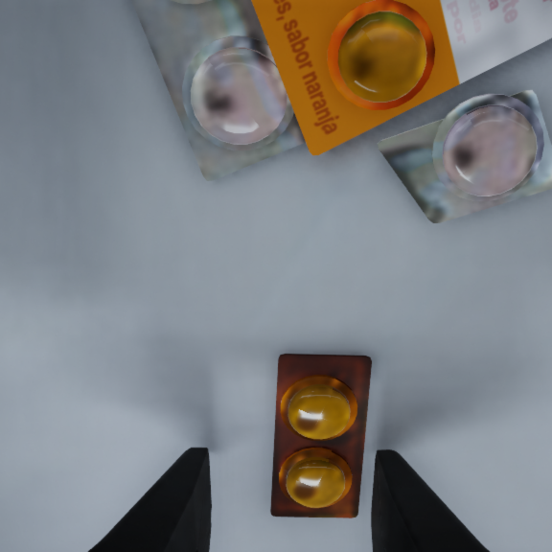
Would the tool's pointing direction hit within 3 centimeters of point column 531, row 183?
No

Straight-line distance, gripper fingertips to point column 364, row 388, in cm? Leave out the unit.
1.8

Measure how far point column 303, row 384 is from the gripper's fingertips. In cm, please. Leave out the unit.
1.5

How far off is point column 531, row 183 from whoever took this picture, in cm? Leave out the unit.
10.1

